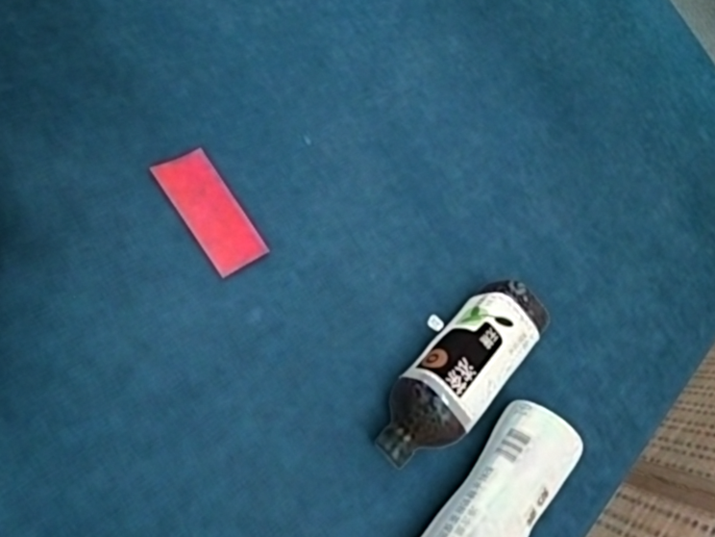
The length of the red paper strip is about 4.3 in.
Edge to edge, the red paper strip spans 1.8 in.
The actual length of the dark brown bottle near (469, 356) is close to 6.7 in.
